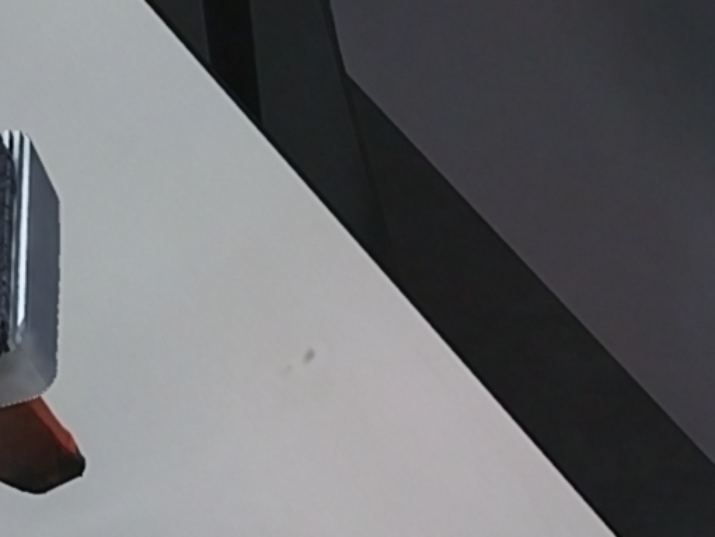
**Question:** distance from camera to the spot at pixel column 293, row 204? A rough figure will do.
**Answer:** 33 in.

**Question:** Determine whether the spot at pixel column 257, row 415 is located at a distance greater than 74 in from the camera.
**Answer:** No.

**Question:** Depth to the spot at pixel column 313, row 154, please. A rough figure will do.
**Answer:** About 52 in from the camera.

**Question:** distance from camera to the spot at pixel column 394, row 512? A rough figure will do.
**Answer:** 30 in, roughly.

